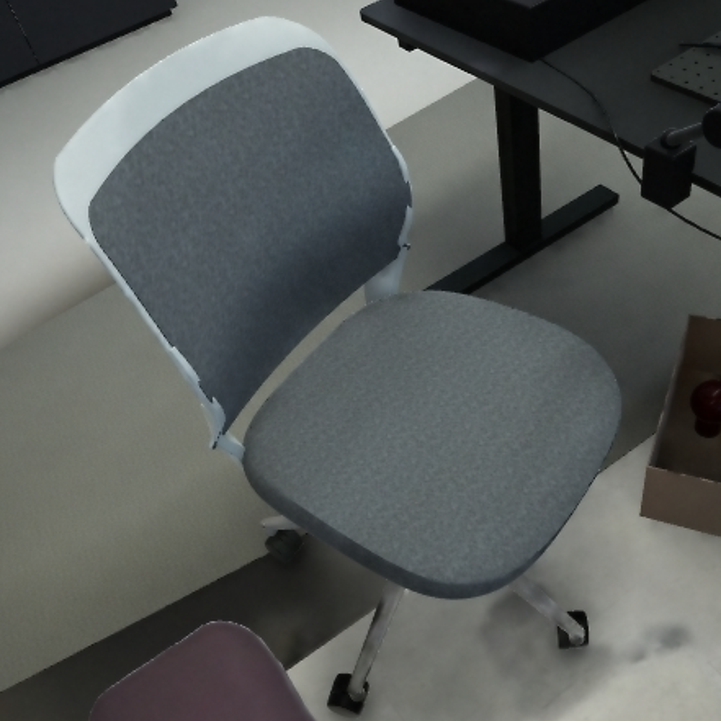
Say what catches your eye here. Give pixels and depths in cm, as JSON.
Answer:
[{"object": "chair", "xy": [380, 465], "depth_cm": 108.3}]

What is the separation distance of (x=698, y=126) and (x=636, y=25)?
566mm

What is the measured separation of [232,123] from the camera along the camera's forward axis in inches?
41.34

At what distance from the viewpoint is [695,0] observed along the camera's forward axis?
130.4cm

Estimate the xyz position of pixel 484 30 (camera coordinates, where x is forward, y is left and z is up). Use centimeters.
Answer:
(131.4, -20.2, 53.5)

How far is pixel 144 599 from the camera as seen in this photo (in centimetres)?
153.5

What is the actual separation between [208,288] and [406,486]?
0.36 meters

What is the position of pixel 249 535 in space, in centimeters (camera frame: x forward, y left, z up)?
(158.8, 22.0, -34.7)

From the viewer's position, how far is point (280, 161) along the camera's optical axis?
1.09m

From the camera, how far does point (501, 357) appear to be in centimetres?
117.5

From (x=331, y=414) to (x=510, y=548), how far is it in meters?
0.33

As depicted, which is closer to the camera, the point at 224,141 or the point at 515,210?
the point at 224,141

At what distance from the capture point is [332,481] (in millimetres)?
1079

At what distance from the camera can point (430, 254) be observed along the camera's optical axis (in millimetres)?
2069

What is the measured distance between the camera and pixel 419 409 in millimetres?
1138

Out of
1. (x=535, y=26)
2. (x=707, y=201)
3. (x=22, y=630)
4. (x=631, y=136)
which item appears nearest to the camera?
(x=631, y=136)

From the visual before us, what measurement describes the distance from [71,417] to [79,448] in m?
0.11

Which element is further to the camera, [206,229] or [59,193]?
[206,229]
